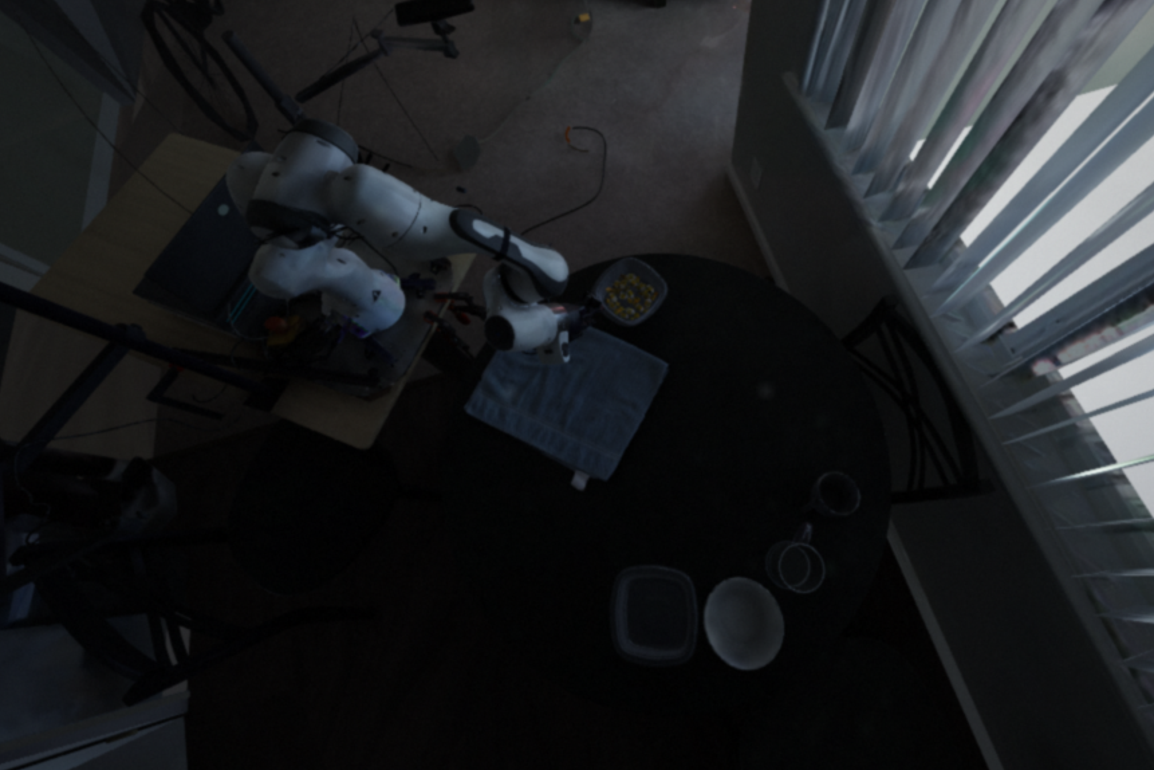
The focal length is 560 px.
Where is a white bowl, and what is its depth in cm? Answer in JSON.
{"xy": [732, 609], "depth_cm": 118.5}
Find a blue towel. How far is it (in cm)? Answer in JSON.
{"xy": [586, 432], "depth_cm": 136.0}
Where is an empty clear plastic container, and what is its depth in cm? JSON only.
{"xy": [656, 633], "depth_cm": 118.3}
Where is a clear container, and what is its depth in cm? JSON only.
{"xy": [644, 270], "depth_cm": 148.5}
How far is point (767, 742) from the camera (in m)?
1.322
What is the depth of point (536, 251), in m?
1.029
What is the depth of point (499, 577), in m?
1.248
